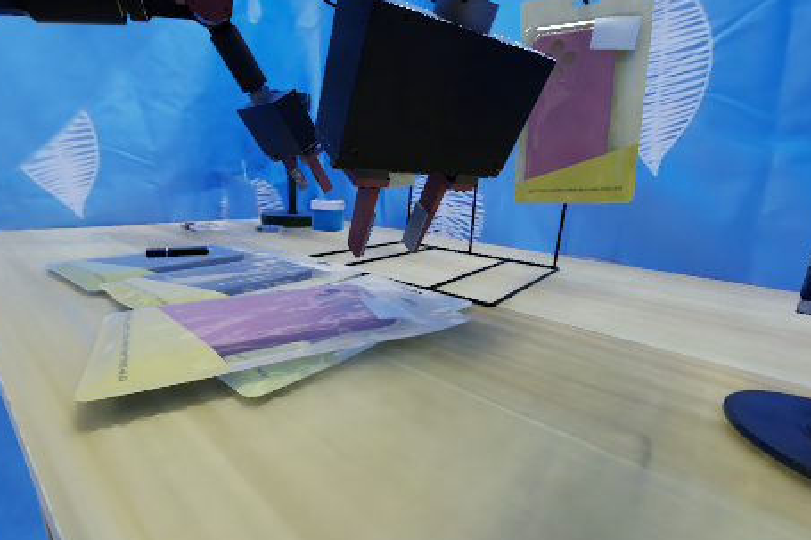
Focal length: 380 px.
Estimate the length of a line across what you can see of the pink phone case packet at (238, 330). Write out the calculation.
Real size ≈ 20.9 cm
Edges: (89, 359), (420, 295)
Size in the image = √((420 - 89)² + (359 - 295)²) = 337 px
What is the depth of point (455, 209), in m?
0.711
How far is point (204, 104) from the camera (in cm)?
70.5
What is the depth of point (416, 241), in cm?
32.8
